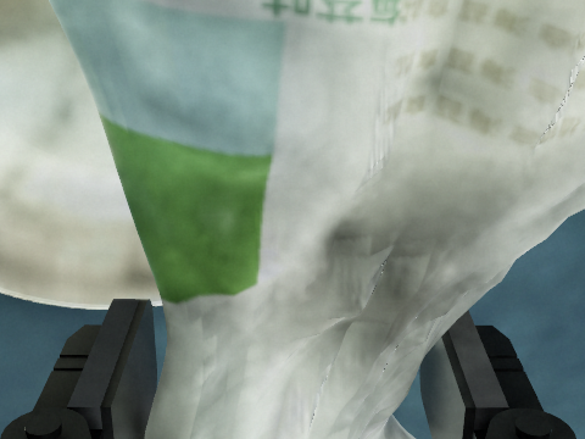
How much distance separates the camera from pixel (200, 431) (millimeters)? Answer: 139 millimeters
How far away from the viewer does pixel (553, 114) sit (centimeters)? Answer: 10 centimeters
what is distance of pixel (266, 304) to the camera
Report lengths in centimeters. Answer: 13 centimeters
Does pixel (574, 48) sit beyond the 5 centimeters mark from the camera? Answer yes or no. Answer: yes
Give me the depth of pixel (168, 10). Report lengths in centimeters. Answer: 10 centimeters
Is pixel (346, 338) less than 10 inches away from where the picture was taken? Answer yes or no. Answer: yes
